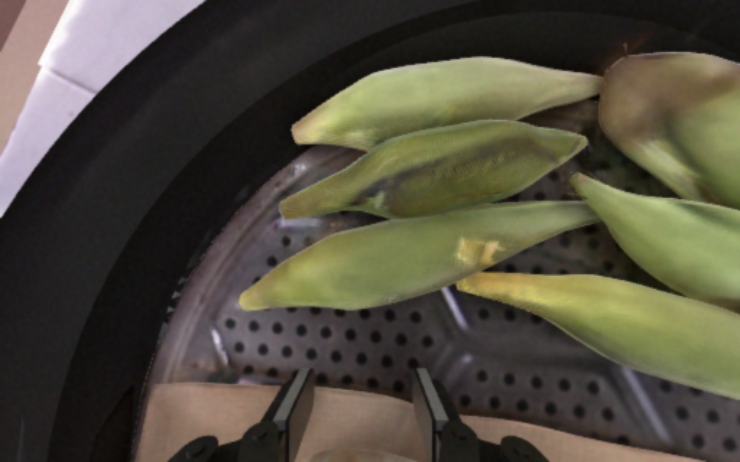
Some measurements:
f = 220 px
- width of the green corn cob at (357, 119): 3 centimetres
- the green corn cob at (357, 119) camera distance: 12 centimetres
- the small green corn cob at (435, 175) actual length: 18 centimetres
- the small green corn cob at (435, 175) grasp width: 4 centimetres
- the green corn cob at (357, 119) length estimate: 16 centimetres
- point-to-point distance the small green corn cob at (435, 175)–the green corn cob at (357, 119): 5 centimetres
